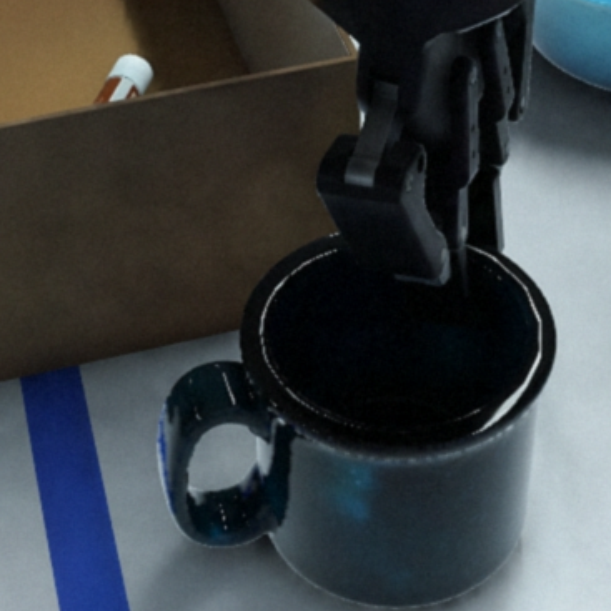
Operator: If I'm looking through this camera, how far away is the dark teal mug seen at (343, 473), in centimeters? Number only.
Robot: 56
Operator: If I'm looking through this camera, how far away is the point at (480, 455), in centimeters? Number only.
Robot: 56
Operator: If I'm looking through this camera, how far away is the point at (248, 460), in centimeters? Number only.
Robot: 66
